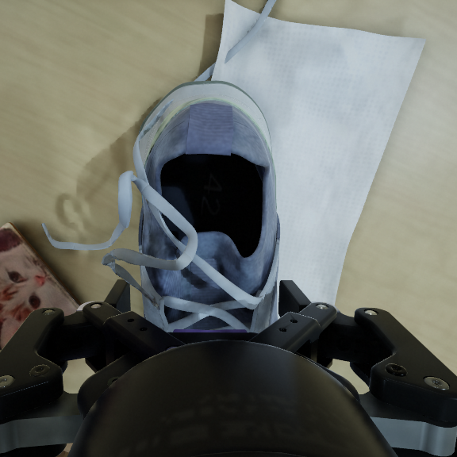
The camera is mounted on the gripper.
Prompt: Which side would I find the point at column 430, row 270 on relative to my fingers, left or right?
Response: right

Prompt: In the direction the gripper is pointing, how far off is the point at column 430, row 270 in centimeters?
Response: 5.7

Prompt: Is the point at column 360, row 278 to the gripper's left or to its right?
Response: right

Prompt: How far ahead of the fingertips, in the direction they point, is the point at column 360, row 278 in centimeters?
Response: 5.8

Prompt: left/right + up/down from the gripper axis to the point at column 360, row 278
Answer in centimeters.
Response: right by 12.7 and down by 1.3

